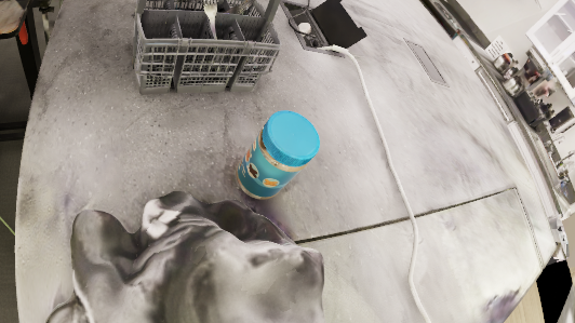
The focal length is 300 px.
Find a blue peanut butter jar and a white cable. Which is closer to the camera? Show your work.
Blue peanut butter jar: pixel (261, 183), depth ~ 40.5 cm
White cable: pixel (397, 180), depth ~ 57.3 cm
Depths: 40.5 < 57.3
Answer: blue peanut butter jar
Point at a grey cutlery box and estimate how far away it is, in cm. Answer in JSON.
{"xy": [179, 36], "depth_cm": 40.2}
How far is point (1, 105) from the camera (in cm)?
123.4
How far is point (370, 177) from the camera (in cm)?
56.2
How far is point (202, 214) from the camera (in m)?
0.380
